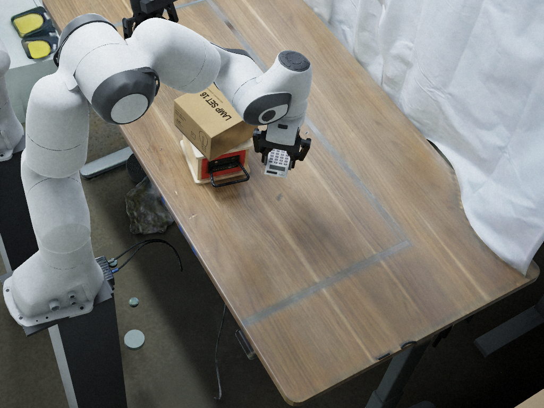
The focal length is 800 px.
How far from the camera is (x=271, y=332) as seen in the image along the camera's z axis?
181.9 centimetres

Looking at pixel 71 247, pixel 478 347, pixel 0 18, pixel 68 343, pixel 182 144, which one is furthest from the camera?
pixel 0 18

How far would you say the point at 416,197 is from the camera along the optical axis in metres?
2.10

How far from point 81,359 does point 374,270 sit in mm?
768

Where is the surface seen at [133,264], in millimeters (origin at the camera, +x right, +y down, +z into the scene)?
(-504, 221, 2891)

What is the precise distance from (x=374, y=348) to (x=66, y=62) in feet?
3.08

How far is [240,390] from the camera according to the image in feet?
8.69

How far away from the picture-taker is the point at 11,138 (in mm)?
2029

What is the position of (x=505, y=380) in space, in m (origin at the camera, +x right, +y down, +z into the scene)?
(0.811, 0.611, 2.766)

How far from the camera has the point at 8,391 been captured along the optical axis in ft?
8.42

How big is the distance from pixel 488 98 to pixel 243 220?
2.209 ft

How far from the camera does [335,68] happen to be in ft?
7.72

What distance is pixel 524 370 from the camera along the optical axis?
2.79m

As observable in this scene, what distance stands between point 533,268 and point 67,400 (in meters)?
1.51

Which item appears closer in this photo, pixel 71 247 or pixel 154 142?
pixel 71 247

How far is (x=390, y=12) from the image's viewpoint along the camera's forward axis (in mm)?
2142

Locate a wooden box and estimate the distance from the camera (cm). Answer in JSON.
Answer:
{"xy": [195, 161], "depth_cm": 201.7}

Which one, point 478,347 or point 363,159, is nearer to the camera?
point 363,159
